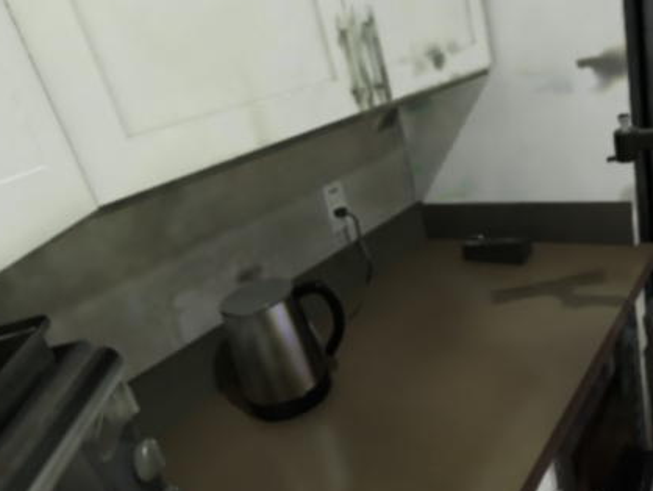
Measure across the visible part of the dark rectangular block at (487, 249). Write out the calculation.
True size: about 17.1 cm
Opposite edges: (462, 249), (532, 251)
Size in pixels = sqrt((532 - 462)^2 + (251 - 249)^2) = 70 px
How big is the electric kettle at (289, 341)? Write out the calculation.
True size: about 20.0 cm
Opposite edges: (272, 278), (304, 392)
Size in pixels = sqrt((304 - 272)^2 + (392 - 278)^2) = 118 px
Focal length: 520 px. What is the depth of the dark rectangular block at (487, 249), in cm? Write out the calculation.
Depth = focal length * true size / size in pixels = 520 * 17.1 / 70 = 127.0 cm
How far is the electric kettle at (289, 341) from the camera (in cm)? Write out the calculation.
Depth = focal length * true size / size in pixels = 520 * 20.0 / 118 = 88.1 cm
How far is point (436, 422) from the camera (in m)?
0.788
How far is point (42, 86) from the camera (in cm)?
50.7
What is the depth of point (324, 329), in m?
1.154
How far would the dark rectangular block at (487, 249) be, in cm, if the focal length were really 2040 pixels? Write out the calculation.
Depth = focal length * true size / size in pixels = 2040 * 17.1 / 70 = 498.3 cm
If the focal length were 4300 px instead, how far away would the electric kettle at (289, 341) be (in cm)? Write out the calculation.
Depth = focal length * true size / size in pixels = 4300 * 20.0 / 118 = 728.8 cm
